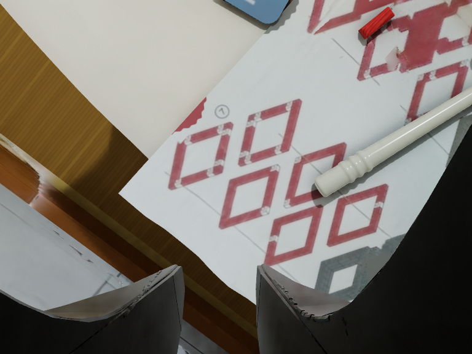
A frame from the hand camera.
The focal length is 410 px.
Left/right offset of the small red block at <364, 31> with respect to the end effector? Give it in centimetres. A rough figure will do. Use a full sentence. The off-center distance of the small red block at <364, 31> from the gripper centerline is 9 cm to the right.
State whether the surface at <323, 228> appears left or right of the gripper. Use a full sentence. Aligning the TCP with the surface at <323, 228> requires a shift to the right.
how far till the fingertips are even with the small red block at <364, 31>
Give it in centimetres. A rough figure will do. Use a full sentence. Ignoring sideways offset, the small red block at <364, 31> is ahead of the fingertips along the gripper's pointing direction by 19 cm.
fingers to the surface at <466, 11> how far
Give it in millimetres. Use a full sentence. The separation between the fingertips and the surface at <466, 11> measures 260 mm.
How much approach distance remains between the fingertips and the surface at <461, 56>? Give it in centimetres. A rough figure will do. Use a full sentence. The along-axis distance from the fingertips to the surface at <461, 56> works out to 19 cm.
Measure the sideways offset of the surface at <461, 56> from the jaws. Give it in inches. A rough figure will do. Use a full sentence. I need to move sideways to line up with the surface at <461, 56>, and the move is 6 in to the right.
